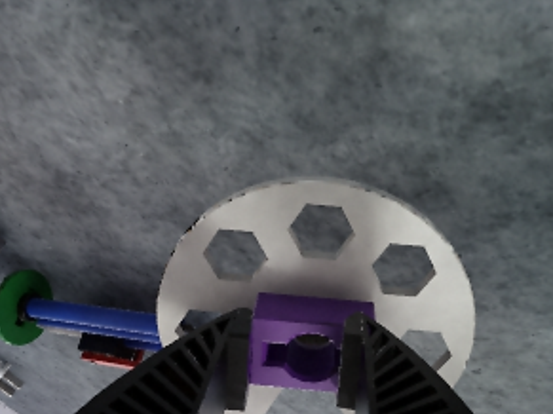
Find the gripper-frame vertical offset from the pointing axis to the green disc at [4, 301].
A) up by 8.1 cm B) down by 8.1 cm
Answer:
B
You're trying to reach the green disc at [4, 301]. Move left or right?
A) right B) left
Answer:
B
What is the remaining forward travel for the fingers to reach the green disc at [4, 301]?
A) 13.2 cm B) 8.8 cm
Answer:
A
